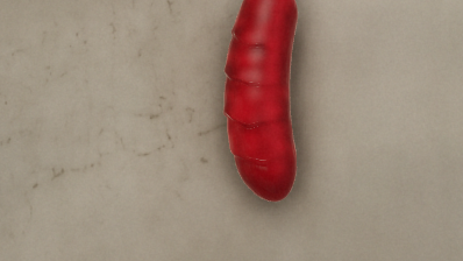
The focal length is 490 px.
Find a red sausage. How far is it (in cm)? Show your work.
Pixel: (255, 80)
Opposite edges: (224, 91), (289, 91)
Span in pixels = 289 - 224 = 65 px
Real span ≈ 2.7 cm
Distance = focal length * real span / span in pixels = 490 * 2.7 / 65 = 20.4 cm
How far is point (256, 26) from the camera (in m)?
0.202
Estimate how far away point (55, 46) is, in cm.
22.4
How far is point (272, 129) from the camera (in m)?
0.197
